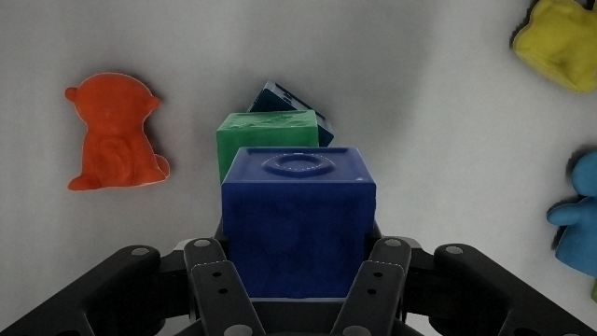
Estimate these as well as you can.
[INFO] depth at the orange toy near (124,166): 32cm
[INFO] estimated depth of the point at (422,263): 15cm
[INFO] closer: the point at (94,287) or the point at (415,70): the point at (94,287)
